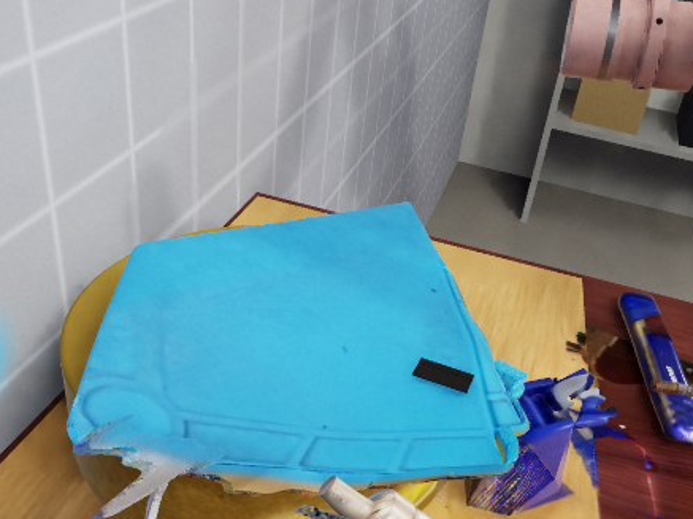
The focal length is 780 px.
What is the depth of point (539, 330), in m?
0.735
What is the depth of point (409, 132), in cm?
174.6
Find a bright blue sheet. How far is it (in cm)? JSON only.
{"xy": [179, 334], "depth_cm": 48.7}
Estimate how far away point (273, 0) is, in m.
0.794
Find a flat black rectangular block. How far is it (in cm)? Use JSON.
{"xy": [422, 369], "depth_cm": 52.8}
